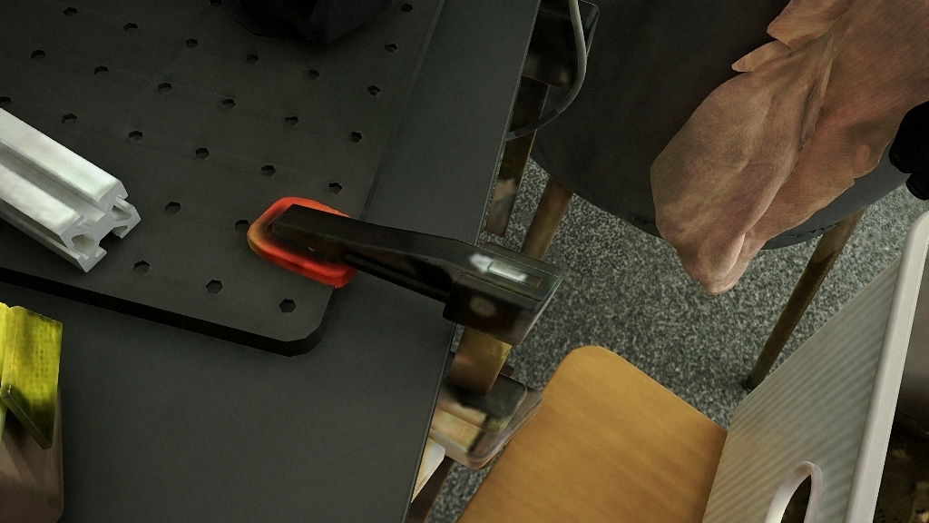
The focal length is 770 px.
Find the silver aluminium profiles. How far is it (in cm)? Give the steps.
Pixel: (90, 210)
Edge pixels: (26, 233), (76, 154)
Size in the image = sqrt((76 - 26)^2 + (233 - 154)^2) = 93 px
Physical size: about 3.2 cm
Depth = focal length * physical size / size in the image = 770 * 3.2 / 93 = 26.5 cm
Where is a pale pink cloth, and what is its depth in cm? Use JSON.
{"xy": [855, 95], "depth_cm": 51.0}
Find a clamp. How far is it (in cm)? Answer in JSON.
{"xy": [473, 291], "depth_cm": 23.7}
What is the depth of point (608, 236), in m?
1.279
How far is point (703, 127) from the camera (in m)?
0.552
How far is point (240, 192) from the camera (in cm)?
27.8
